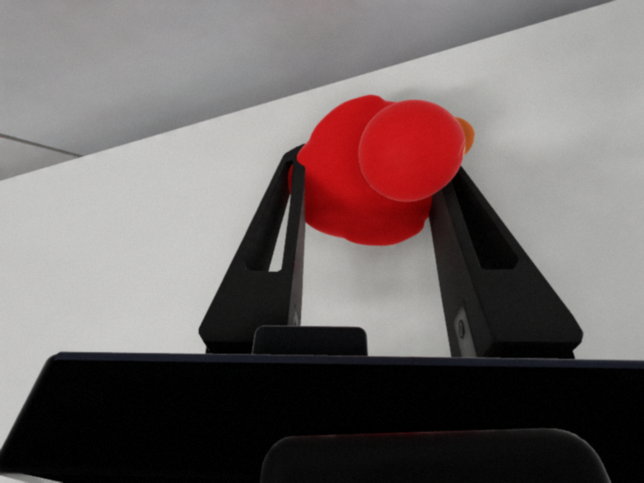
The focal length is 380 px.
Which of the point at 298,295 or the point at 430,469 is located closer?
the point at 430,469

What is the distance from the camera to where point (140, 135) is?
176 millimetres

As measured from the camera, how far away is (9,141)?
0.470 ft

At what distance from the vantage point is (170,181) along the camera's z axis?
15.5cm

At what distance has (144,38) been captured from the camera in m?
0.11

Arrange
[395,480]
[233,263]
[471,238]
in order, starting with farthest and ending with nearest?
[471,238]
[233,263]
[395,480]

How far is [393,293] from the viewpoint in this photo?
0.502 feet

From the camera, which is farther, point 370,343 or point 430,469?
point 370,343

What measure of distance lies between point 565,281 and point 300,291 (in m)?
0.12

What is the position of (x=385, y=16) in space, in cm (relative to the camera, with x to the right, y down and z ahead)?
(2.3, -8.2, 13.8)

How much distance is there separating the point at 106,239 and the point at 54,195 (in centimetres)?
2.9

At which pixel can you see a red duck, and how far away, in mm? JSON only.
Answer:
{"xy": [387, 185], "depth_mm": 95}

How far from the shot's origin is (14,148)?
15.1 centimetres

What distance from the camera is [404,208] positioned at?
0.11 metres

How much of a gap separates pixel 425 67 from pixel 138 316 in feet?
0.51

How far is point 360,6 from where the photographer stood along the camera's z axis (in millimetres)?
126

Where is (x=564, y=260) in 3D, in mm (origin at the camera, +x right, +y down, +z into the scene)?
(96, 7, 149)

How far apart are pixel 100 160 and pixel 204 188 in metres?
0.04
